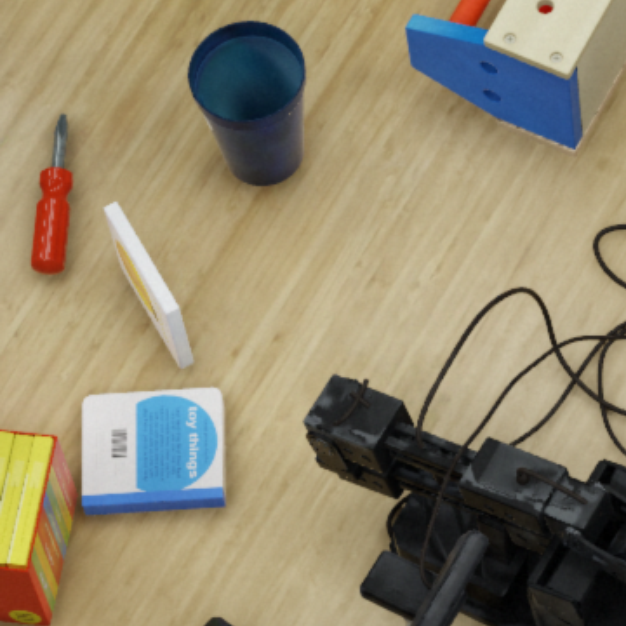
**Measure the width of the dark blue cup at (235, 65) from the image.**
0.08 m

